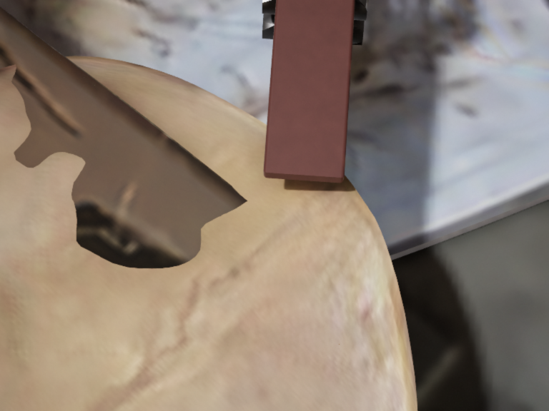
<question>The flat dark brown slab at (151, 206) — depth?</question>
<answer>The flat dark brown slab at (151, 206) appears at a camera distance of 40.2 centimeters.</answer>
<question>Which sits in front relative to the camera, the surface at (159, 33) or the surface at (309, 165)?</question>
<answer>Of the two, the surface at (159, 33) and the surface at (309, 165), the one nearest the camera is the surface at (309, 165).</answer>
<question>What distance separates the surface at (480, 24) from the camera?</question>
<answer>The surface at (480, 24) appears at a camera distance of 52.5 centimeters.</answer>
